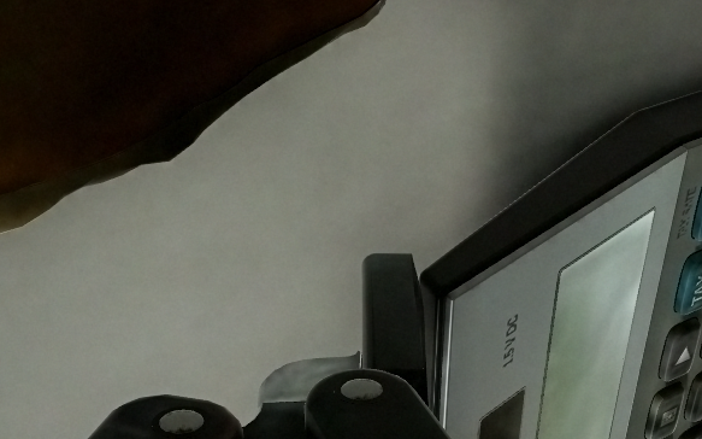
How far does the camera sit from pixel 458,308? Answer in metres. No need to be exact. 0.16 m.
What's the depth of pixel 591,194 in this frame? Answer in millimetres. 178 mm.
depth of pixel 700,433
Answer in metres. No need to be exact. 0.24 m.
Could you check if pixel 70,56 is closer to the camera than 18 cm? Yes.
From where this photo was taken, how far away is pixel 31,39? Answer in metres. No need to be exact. 0.09 m.
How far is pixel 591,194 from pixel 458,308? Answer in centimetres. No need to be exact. 3 cm.
